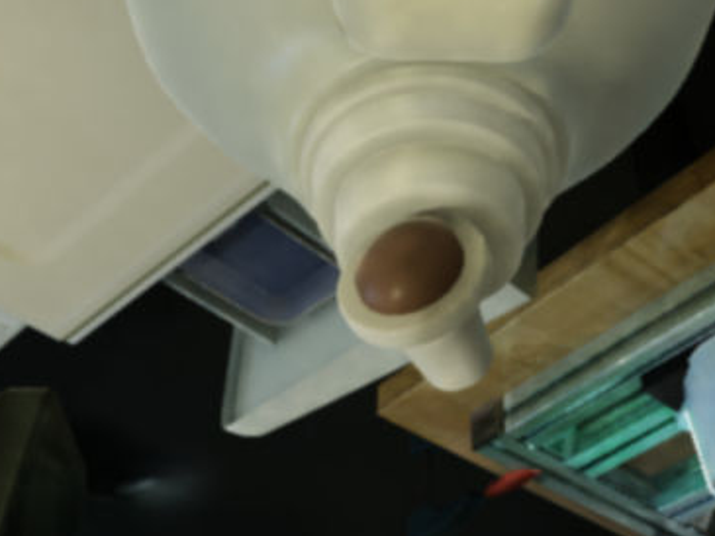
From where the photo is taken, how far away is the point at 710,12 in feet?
0.81

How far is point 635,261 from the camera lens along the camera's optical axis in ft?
2.60

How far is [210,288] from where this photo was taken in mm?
646

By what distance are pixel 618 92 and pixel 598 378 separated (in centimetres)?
62.9

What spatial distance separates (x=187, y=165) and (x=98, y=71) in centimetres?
6.1

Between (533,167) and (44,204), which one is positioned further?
(44,204)

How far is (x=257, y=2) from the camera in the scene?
215 millimetres

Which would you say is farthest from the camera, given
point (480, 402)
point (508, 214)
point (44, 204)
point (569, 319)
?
point (480, 402)

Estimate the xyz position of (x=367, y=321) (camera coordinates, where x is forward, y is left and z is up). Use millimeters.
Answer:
(191, -2, -10)

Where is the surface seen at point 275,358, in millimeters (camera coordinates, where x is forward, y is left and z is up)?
(675, 52, -59)

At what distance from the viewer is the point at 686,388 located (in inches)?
31.78

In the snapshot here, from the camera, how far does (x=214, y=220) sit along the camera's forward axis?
0.53 m

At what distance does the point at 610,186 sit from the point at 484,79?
173.0 centimetres

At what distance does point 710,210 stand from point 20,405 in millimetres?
697

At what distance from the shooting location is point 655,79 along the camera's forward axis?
0.25 m

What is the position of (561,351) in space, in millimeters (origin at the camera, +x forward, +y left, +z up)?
(877, -174, -71)

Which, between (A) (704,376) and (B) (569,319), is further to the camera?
(B) (569,319)

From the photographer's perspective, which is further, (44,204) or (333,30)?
(44,204)

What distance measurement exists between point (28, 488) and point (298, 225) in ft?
1.59

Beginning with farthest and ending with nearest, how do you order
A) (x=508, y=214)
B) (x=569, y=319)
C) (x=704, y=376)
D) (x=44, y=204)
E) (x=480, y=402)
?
(x=480, y=402)
(x=569, y=319)
(x=704, y=376)
(x=44, y=204)
(x=508, y=214)

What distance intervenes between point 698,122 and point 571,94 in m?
1.65

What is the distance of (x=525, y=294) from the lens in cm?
56.1

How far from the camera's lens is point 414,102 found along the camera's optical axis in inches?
8.00
